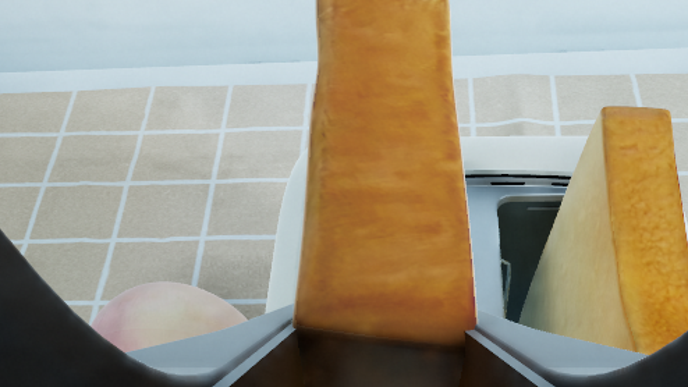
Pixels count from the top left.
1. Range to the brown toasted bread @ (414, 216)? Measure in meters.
0.097 meters
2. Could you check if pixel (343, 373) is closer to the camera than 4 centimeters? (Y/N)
N
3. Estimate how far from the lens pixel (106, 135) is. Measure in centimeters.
53.8 centimeters
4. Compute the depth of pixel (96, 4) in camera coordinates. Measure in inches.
21.4 inches
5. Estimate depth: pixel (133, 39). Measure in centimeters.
56.3 centimeters
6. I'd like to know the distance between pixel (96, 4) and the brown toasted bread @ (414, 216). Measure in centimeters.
48.5 centimeters
